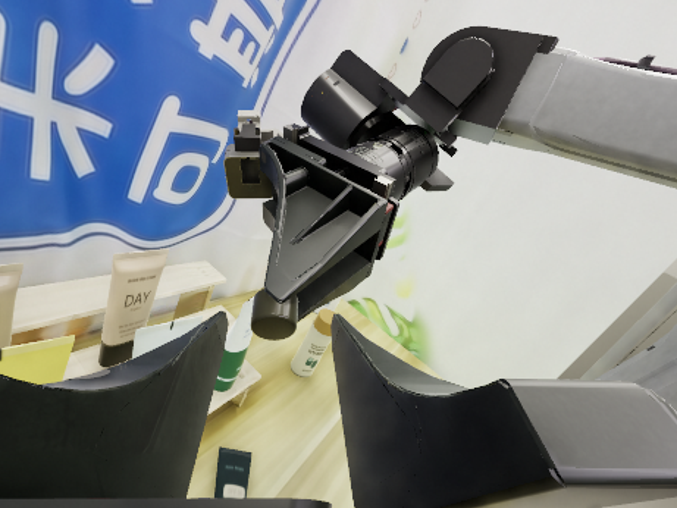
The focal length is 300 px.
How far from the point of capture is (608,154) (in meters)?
0.209

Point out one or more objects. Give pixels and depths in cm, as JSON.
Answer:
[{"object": "beige cream tube", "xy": [138, 289], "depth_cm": 22.9}, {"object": "white container", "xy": [312, 348], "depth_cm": 44.6}]

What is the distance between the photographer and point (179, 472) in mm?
90

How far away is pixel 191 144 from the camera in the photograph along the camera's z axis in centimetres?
31.8

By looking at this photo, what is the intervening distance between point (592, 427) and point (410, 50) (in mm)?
714

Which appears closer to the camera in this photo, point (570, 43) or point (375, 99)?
point (375, 99)

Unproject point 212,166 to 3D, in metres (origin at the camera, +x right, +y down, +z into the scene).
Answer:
(-0.180, -0.123, 0.388)

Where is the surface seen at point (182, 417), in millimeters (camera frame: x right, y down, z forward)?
(-51, 52, 90)

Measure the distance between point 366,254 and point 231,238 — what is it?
358 millimetres

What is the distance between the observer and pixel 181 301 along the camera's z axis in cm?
39.7

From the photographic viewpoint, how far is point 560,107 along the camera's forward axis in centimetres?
20.6

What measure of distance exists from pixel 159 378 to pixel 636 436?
0.087 meters

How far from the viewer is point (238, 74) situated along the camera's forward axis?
31.3 centimetres

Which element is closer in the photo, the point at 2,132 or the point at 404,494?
the point at 404,494

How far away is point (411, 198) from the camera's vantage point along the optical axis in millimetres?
683

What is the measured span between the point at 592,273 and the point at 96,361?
72.2cm

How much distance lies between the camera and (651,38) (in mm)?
504

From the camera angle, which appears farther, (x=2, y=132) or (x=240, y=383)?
(x=240, y=383)
